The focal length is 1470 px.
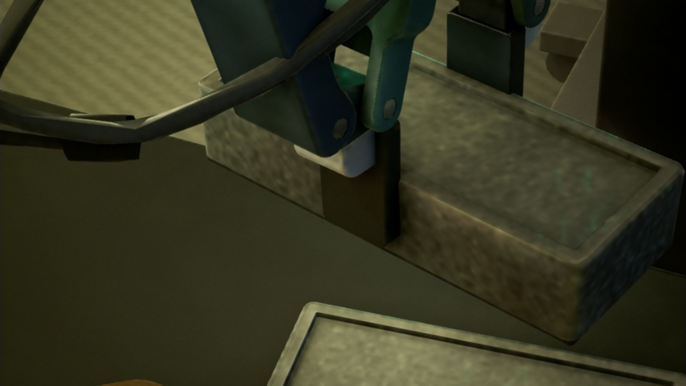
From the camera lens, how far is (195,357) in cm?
50.2

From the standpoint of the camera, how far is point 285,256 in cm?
54.0

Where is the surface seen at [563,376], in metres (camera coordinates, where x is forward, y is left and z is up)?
(0.453, -0.068, -0.057)

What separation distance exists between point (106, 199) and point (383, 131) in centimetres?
24.5

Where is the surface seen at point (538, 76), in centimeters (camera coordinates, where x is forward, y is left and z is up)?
(187.0, -25.0, 14.8)

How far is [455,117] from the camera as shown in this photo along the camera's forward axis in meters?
0.388

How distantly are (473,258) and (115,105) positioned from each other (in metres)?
1.533

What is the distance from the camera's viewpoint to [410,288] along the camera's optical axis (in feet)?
1.720

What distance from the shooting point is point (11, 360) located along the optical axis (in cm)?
50.4

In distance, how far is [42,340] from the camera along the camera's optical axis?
1.676ft

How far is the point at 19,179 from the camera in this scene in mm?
580

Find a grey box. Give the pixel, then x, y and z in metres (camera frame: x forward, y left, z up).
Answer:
(501, 163), at (0.372, -0.040, 0.007)

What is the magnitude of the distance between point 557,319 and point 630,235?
2.7 centimetres

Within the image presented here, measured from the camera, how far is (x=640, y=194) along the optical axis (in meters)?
0.357

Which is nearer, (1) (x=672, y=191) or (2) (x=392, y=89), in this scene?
(2) (x=392, y=89)

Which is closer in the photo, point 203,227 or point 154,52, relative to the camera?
point 203,227

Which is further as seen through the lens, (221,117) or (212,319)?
(212,319)

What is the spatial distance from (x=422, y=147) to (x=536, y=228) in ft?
0.138
